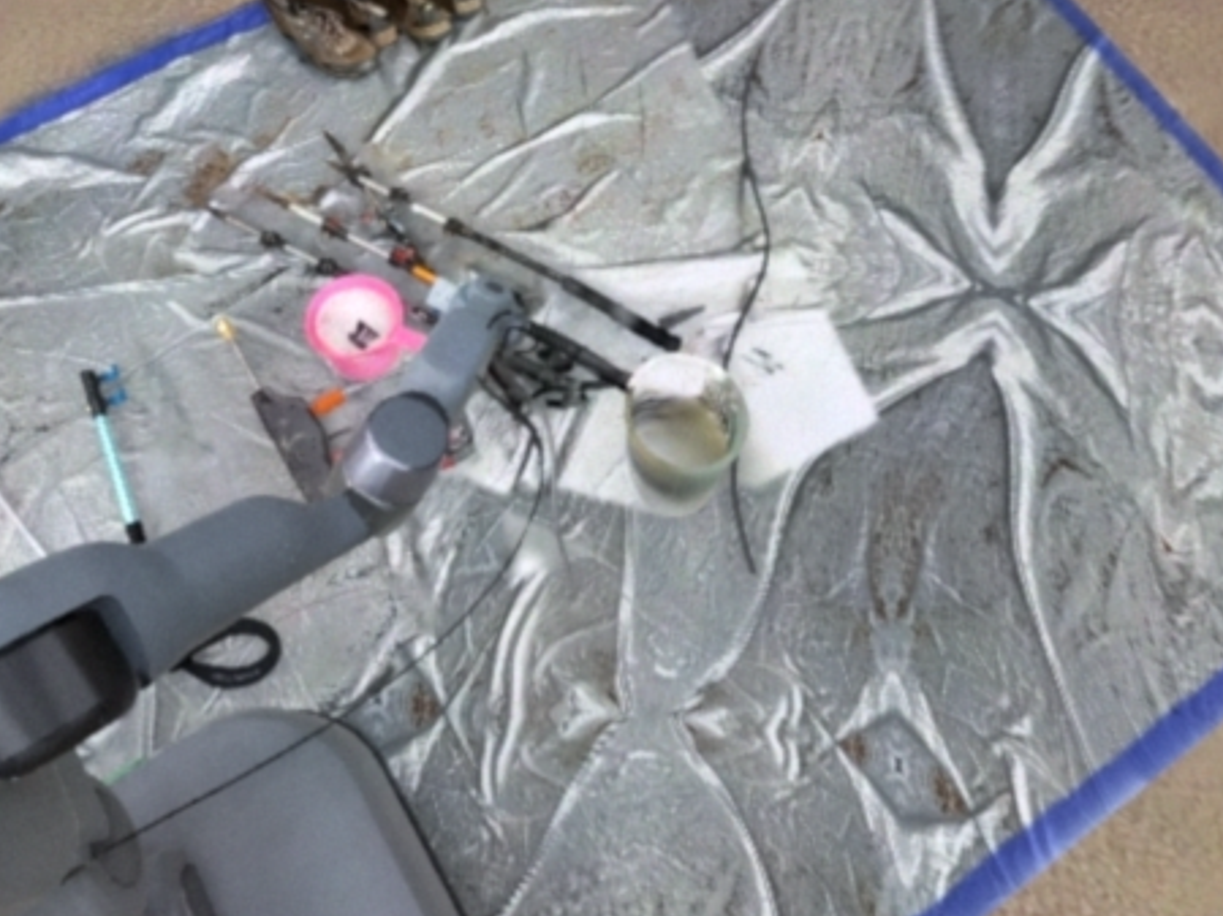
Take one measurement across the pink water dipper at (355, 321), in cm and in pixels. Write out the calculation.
Physical span ≈ 16.6 cm
Opposite edges: (329, 282), (388, 369)
Apparent span = √((388 - 329)² + (369 - 282)²) = 105 px
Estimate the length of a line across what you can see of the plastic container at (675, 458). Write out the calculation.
Physical span ≈ 16.6 cm
Opposite edges: (625, 434), (746, 434)
Apparent span = 746 - 625 = 121 px
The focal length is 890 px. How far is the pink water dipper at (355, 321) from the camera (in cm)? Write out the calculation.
Depth = focal length × physical span / apparent span = 890 × 16.6 / 105 = 140.7 cm
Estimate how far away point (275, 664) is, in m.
1.290
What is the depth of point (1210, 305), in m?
1.571
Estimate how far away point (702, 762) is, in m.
1.253
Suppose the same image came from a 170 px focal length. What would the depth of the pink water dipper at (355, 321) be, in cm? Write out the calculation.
Depth = focal length × physical span / apparent span = 170 × 16.6 / 105 = 26.9 cm
